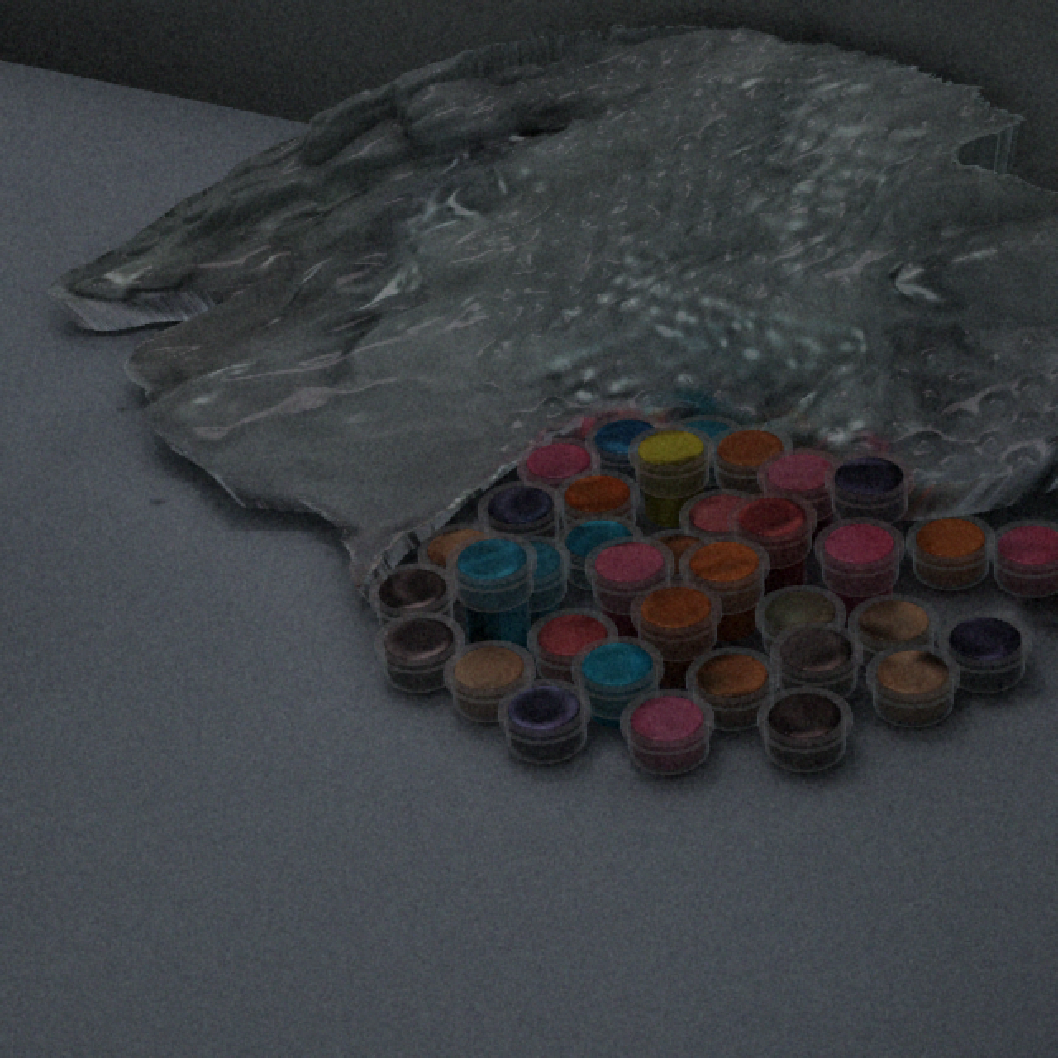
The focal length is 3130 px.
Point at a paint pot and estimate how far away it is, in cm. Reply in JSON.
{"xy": [552, 723], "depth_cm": 83.9}
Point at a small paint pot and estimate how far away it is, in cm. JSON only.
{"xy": [748, 571], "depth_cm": 87.1}
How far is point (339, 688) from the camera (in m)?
0.880
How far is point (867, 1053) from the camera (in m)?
0.746
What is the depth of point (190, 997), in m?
0.781
